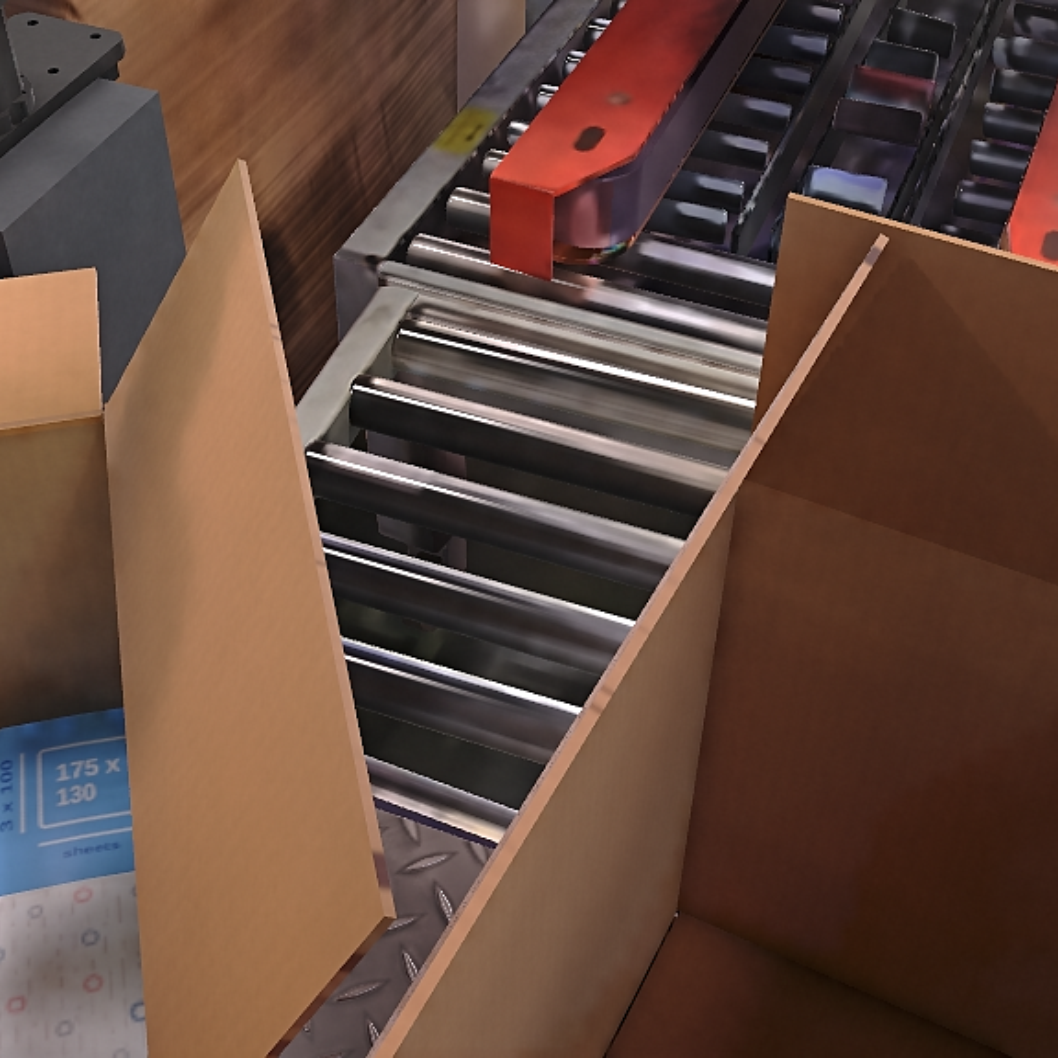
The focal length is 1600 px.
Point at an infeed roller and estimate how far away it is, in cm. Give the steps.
Position in the image: (467, 504)
Edge pixels: (480, 543), (496, 489)
Apparent span = √((496 − 480)² + (543 − 489)²) = 56 px
True span ≈ 3.8 cm
Distance = focal length × true span ÷ apparent span = 1600 × 3.8 ÷ 56 = 108.6 cm
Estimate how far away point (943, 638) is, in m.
0.630
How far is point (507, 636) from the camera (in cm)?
101.2
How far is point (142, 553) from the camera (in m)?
0.565
